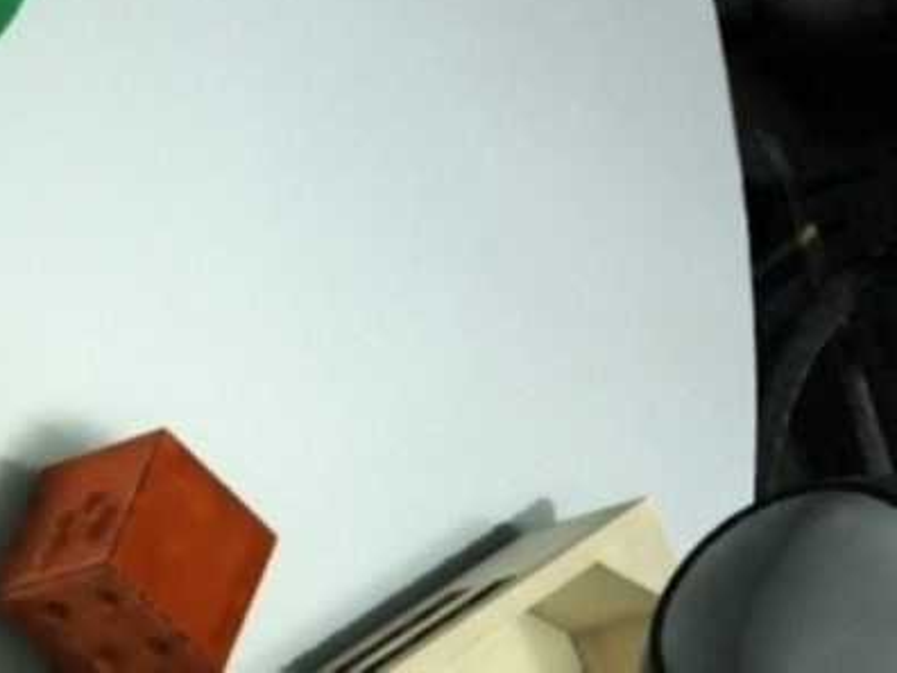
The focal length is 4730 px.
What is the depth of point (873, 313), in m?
3.073
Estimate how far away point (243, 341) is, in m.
1.528
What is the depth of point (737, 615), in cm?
101.6
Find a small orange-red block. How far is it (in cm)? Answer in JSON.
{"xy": [130, 569], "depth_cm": 138.6}
